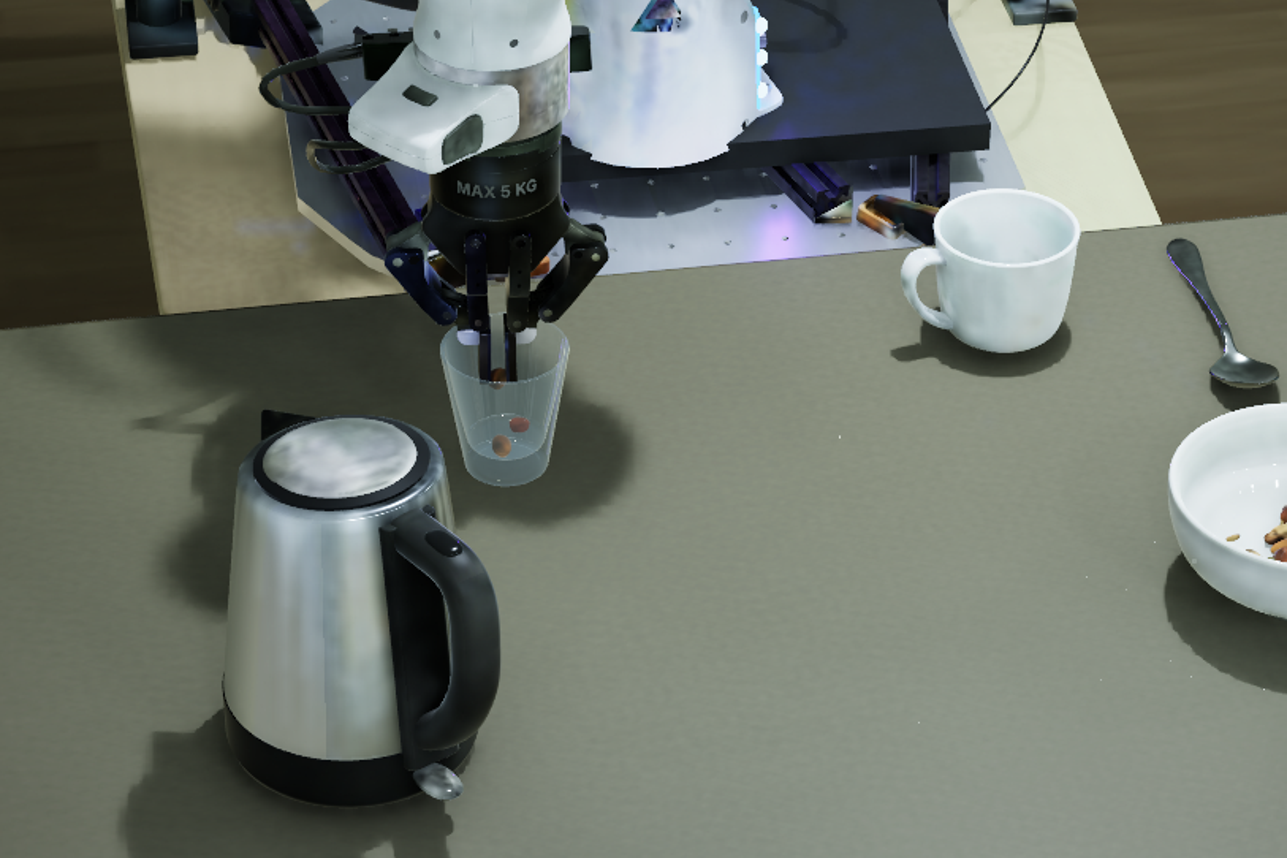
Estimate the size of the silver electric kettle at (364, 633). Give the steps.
True size ≈ 20.9 cm
Edges: (352, 808), (380, 416)
Apparent size = √((380 − 352)² + (808 − 416)²) = 393 px
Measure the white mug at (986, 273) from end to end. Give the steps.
True size ≈ 10.5 cm
Edges: (969, 345), (1008, 188)
Apparent size = √((1008 − 969)² + (345 − 188)²) = 162 px
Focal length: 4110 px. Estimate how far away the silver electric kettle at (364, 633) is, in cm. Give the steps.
Distance = focal length × true size ÷ apparent size = 4110 × 20.9 ÷ 393 = 218.6 cm
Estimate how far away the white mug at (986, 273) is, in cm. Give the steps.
Distance = focal length × true size ÷ apparent size = 4110 × 10.5 ÷ 162 = 266.4 cm
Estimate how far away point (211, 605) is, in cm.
233.8
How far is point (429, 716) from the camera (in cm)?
215.2
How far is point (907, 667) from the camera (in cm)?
230.0
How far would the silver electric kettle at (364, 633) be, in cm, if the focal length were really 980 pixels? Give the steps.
Distance = focal length × true size ÷ apparent size = 980 × 20.9 ÷ 393 = 52.1 cm
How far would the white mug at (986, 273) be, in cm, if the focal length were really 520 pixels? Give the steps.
Distance = focal length × true size ÷ apparent size = 520 × 10.5 ÷ 162 = 33.7 cm
